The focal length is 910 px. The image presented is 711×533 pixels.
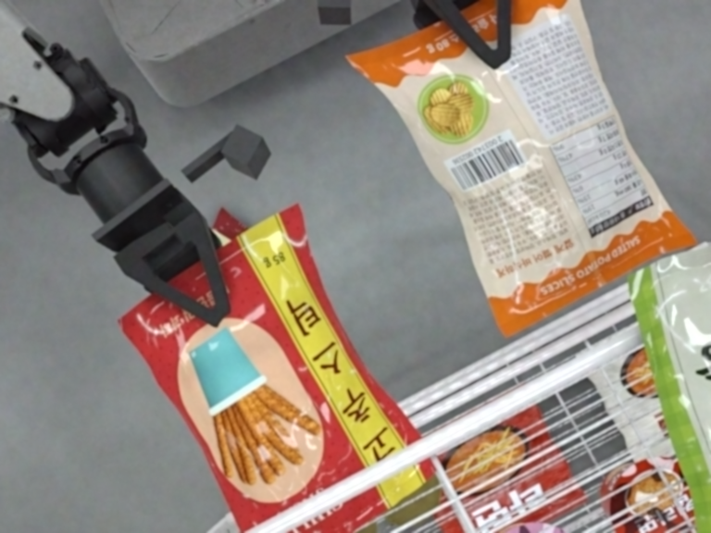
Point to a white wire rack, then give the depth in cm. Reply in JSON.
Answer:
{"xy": [449, 433], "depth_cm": 48.8}

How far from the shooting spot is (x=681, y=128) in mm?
1388

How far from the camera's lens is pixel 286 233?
2.154ft

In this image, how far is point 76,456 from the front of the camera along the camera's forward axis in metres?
1.348

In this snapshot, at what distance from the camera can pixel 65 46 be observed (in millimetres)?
1436

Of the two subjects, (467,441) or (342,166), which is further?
(342,166)

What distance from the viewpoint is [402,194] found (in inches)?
54.61

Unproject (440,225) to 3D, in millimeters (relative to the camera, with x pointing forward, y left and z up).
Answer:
(1379, -129, 63)

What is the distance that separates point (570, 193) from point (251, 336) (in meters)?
0.255

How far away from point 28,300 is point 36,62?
804 mm

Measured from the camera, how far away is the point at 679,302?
0.470 m

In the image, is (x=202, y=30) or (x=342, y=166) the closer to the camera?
(x=202, y=30)

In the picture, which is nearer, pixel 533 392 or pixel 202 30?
pixel 533 392

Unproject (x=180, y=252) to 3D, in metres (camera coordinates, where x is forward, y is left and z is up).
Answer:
(0.638, 0.123, 0.010)

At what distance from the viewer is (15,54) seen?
64.5 centimetres

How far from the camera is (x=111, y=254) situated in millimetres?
1388

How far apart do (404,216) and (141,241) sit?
2.582ft

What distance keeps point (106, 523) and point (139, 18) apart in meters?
0.722
